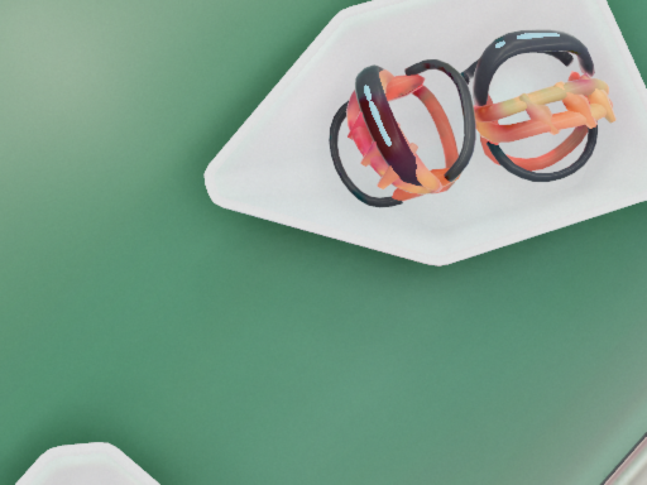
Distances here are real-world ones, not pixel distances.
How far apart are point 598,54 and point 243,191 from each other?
4.66 inches

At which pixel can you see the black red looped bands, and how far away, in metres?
(372,104), 0.295 metres

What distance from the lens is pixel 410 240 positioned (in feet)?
1.002

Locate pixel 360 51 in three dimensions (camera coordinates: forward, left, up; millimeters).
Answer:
(326, -11, 59)

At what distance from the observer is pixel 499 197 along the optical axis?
1.079 feet

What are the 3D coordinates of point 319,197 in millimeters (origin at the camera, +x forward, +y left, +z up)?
(315, 1, 13)

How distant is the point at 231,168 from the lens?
30.3 cm

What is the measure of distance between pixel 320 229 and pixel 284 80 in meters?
0.046

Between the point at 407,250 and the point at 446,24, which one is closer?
the point at 407,250

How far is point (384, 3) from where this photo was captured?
318 mm

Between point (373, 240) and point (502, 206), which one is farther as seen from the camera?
point (502, 206)

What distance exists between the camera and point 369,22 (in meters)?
0.320

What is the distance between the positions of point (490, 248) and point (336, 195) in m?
0.051

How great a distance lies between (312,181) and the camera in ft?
1.047

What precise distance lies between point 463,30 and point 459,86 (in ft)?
0.128

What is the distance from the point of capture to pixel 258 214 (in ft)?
0.972

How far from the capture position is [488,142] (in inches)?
12.52
